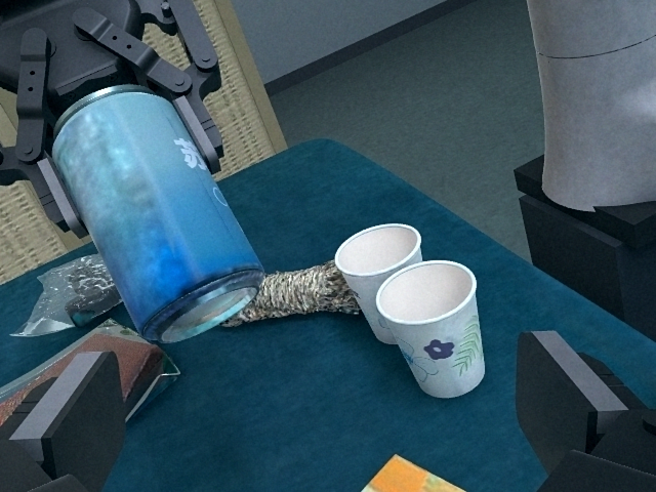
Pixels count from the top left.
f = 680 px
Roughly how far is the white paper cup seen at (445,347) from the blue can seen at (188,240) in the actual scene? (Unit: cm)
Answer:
23.8 cm
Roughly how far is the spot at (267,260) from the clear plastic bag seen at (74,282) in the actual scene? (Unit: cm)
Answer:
24.4 cm
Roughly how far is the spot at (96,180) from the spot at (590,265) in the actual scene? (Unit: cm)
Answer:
49.0 cm
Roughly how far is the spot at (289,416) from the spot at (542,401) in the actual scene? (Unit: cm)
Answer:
43.2 cm
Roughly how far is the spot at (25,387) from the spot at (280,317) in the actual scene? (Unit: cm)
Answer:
26.0 cm
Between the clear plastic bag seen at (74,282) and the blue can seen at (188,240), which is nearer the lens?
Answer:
The blue can
